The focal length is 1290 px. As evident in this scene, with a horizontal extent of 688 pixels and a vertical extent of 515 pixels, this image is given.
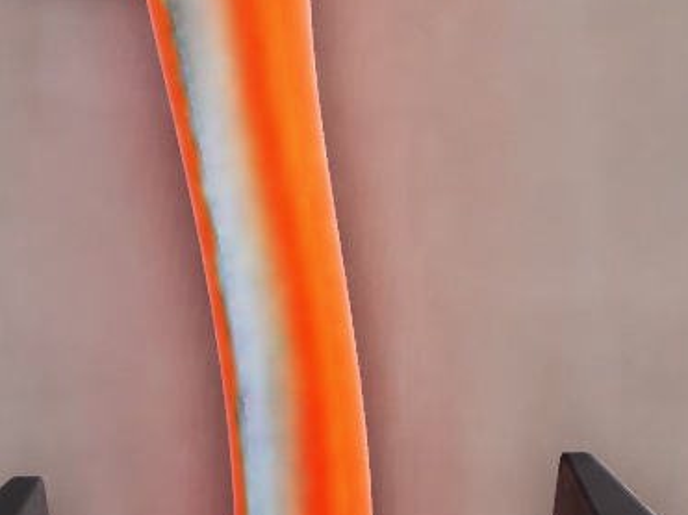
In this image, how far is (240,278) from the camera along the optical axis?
14.1cm

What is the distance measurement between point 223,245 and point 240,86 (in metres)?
0.02

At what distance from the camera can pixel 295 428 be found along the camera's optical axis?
0.14m

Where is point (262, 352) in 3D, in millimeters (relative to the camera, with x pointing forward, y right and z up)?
(139, -9, -10)

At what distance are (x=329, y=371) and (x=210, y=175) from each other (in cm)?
2.5

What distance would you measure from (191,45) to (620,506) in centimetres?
6.7

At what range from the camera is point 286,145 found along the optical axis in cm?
14.1

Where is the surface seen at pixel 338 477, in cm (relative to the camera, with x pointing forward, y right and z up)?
(13.9, -0.1, -2.3)

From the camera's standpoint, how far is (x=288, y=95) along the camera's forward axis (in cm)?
14.2

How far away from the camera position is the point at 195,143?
0.14 meters

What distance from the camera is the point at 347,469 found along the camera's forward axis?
0.458 ft

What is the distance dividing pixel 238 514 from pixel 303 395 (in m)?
0.01

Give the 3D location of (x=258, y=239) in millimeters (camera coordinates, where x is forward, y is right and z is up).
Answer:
(140, -9, 2)

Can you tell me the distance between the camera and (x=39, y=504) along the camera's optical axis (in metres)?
0.13

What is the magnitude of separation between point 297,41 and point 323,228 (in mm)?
21

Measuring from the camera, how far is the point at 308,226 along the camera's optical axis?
14.1 cm

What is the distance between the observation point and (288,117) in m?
0.14

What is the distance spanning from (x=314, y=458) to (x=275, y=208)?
0.03 metres
